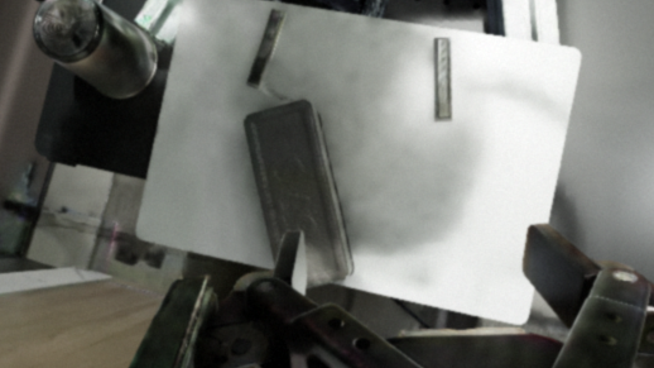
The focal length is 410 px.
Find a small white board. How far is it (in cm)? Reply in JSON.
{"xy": [402, 114], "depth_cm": 30.0}
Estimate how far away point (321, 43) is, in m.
0.31
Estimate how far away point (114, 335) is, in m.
0.87
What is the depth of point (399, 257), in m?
0.30
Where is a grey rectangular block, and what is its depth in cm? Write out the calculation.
Location: (293, 146)
Edge pixels: (278, 106), (319, 285)
Apparent size = √((319 - 278)² + (285 - 106)²) = 184 px
Real size ≈ 12.5 cm
Depth = focal length × real size / apparent size = 410 × 12.5 / 184 = 27.9 cm
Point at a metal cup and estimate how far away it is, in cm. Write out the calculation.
Location: (110, 39)
Edge pixels: (75, 74), (115, 12)
Apparent size = √((115 - 75)² + (74 - 12)²) = 74 px
Real size ≈ 6.1 cm
Depth = focal length × real size / apparent size = 410 × 6.1 / 74 = 33.8 cm
